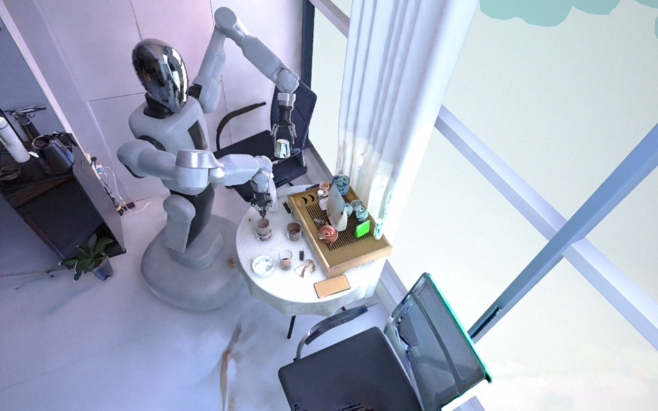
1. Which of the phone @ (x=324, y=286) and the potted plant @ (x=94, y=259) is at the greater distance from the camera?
The potted plant lies farther out.
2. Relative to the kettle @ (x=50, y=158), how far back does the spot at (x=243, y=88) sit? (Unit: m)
About 0.64 m.
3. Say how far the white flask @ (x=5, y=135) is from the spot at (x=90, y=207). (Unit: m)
Approximately 0.49 m.
